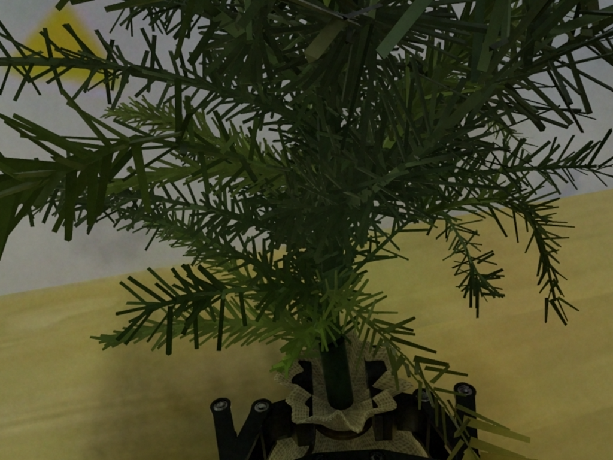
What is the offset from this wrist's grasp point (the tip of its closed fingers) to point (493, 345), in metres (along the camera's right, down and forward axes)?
(0.110, 0.018, 0.099)

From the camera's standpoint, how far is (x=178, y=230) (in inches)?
5.71

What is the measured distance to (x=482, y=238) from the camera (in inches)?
15.48

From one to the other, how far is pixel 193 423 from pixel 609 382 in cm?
23.9

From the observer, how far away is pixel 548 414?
0.222 m

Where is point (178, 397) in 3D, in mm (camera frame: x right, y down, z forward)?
(-78, 102, 251)

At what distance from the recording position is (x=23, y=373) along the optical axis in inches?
10.95

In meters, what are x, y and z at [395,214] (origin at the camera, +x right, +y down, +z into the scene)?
(0.015, -0.003, 0.070)

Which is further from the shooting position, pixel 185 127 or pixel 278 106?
pixel 278 106

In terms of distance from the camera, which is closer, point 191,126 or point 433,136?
point 433,136

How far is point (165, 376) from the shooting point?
0.874ft

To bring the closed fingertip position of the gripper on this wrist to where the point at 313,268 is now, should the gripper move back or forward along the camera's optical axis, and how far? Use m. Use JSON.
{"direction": "back", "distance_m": 0.031}

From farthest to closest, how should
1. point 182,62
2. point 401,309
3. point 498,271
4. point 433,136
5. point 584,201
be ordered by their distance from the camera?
point 584,201 → point 401,309 → point 498,271 → point 182,62 → point 433,136

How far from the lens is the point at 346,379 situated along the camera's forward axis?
0.150 meters

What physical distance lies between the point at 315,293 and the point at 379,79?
0.080 metres

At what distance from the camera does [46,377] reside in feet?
0.896

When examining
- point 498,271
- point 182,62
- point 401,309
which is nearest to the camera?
point 182,62

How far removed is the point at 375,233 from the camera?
0.459ft

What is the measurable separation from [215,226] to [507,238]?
344 mm

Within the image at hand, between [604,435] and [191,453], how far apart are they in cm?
21.2

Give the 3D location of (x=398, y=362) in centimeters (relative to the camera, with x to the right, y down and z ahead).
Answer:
(2.2, 3.1, 9.6)

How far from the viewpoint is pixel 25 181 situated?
5.4 centimetres

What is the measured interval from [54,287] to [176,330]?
30.4 cm

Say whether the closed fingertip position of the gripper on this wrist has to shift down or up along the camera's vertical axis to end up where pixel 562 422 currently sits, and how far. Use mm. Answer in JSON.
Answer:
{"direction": "down", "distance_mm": 44}

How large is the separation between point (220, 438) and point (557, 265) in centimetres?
32.0

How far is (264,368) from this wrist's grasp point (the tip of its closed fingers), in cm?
10.9
